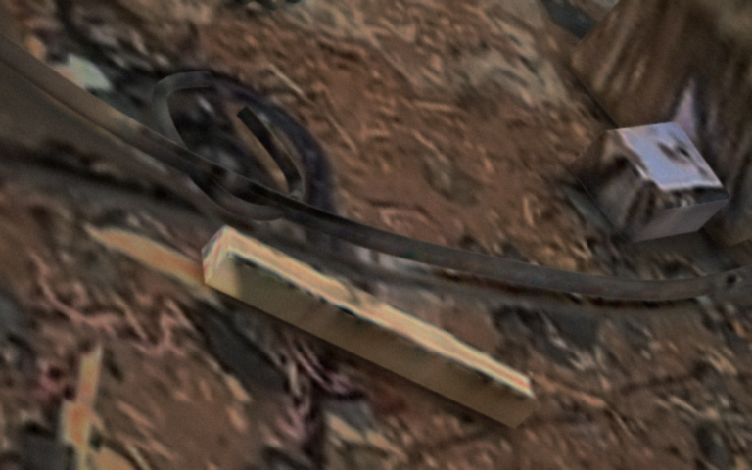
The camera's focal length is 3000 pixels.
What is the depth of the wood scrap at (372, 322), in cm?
100.0
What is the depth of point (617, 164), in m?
1.13
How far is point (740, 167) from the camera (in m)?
1.16
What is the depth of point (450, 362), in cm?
96.6
